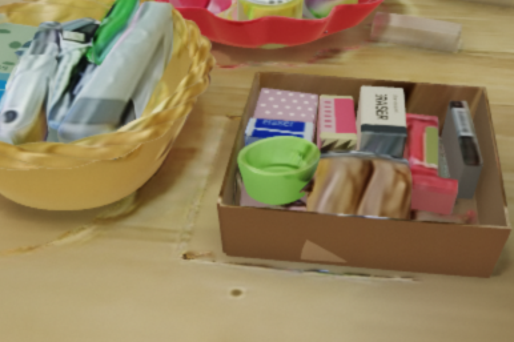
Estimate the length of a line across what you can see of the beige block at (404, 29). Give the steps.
Physical size ≈ 6.6 cm
Edge pixels: (371, 25), (460, 37)
Size in pixels = √((460 - 371)² + (37 - 25)²) = 90 px
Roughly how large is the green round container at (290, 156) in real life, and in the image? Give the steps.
Physical size ≈ 4.2 cm
Edge pixels: (242, 179), (319, 160)
Size in pixels = √((319 - 242)² + (179 - 160)²) = 79 px
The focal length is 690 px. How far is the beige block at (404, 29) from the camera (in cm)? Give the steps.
Distance from the camera = focal length × physical size / size in pixels = 690 × 6.6 / 90 = 50.6 cm
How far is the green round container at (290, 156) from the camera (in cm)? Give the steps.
Distance from the camera = focal length × physical size / size in pixels = 690 × 4.2 / 79 = 36.7 cm
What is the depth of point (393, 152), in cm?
38.8
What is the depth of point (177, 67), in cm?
43.1
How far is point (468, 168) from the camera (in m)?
0.373
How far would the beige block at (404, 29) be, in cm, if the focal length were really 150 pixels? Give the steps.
Distance from the camera = focal length × physical size / size in pixels = 150 × 6.6 / 90 = 11.0 cm
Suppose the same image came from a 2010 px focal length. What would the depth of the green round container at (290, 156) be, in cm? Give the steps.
Distance from the camera = focal length × physical size / size in pixels = 2010 × 4.2 / 79 = 106.9 cm
